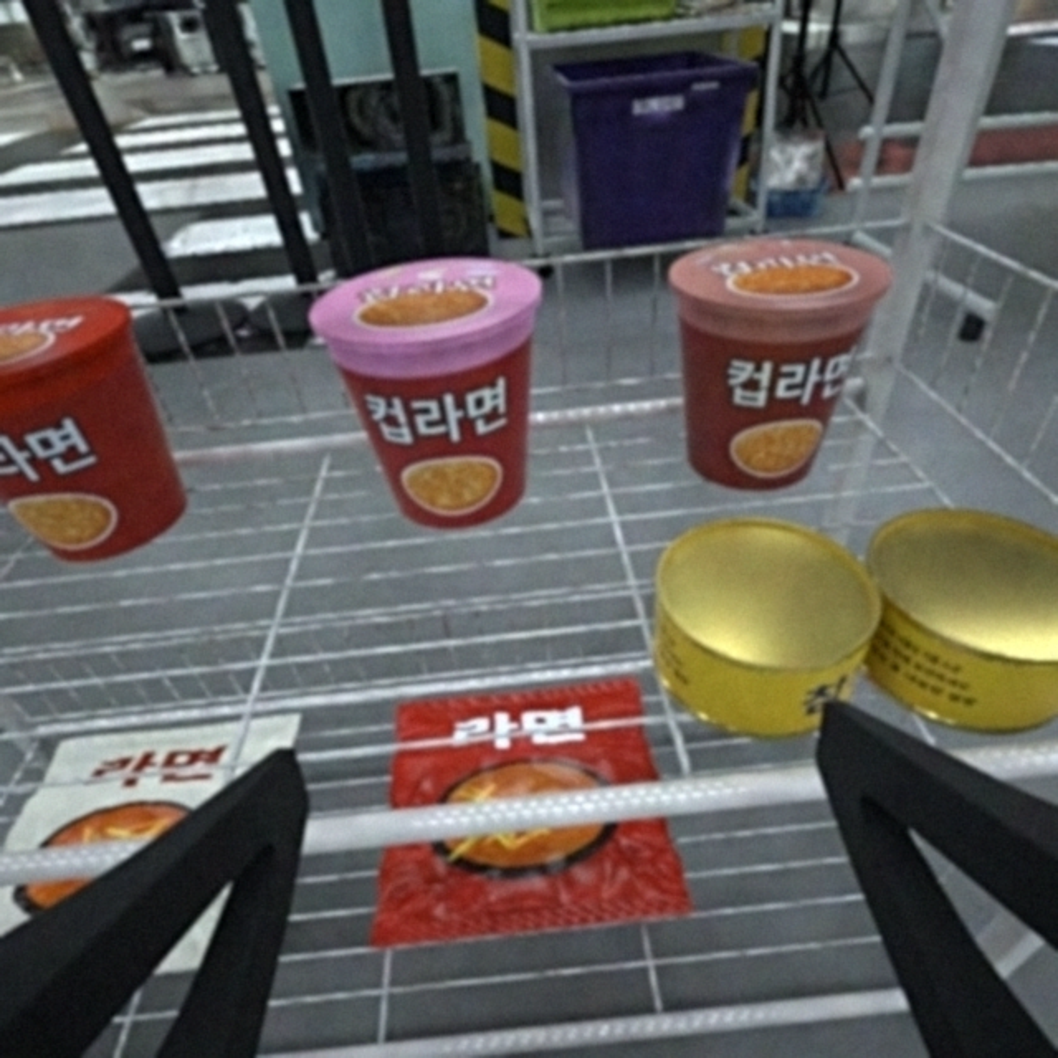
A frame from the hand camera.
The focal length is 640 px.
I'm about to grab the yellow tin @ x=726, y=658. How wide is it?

69 millimetres.

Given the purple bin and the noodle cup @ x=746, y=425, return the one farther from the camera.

The purple bin.

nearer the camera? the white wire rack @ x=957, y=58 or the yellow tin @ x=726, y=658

The yellow tin.

